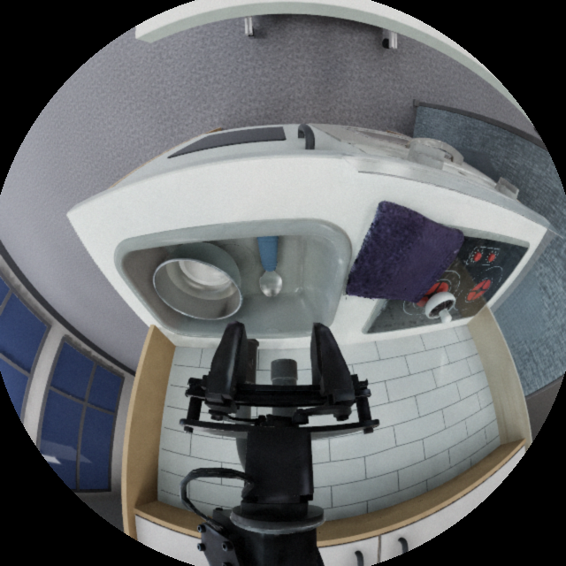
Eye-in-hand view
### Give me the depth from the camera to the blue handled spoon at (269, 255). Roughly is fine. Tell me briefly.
I'd estimate 23 centimetres.

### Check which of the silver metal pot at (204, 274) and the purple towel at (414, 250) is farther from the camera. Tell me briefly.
I think the silver metal pot.

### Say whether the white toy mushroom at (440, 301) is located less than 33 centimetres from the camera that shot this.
yes

